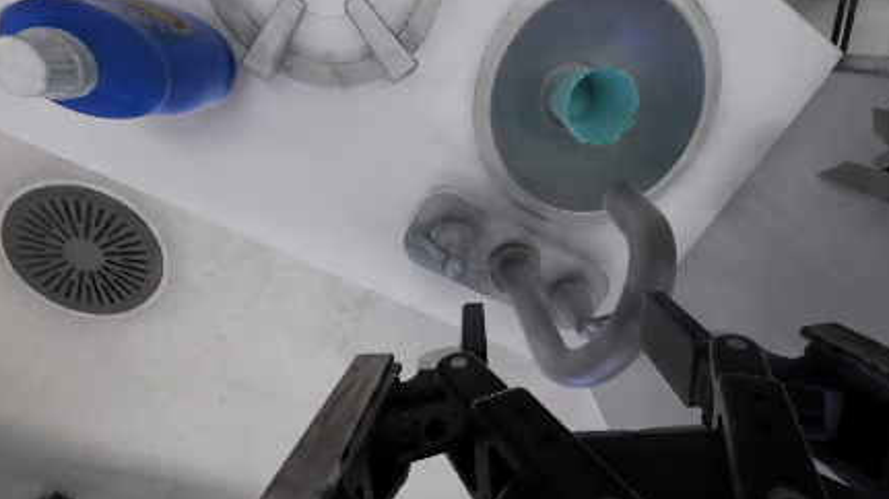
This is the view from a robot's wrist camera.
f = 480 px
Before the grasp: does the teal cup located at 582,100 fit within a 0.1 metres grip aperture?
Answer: yes
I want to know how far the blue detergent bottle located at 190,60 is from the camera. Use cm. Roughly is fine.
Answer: roughly 22 centimetres
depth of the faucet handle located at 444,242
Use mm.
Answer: roughly 298 millimetres
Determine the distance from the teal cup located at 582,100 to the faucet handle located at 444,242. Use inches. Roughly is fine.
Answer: roughly 7 inches
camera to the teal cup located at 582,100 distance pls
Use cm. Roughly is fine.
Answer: roughly 37 centimetres
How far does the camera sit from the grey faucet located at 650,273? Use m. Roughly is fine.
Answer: roughly 0.19 metres
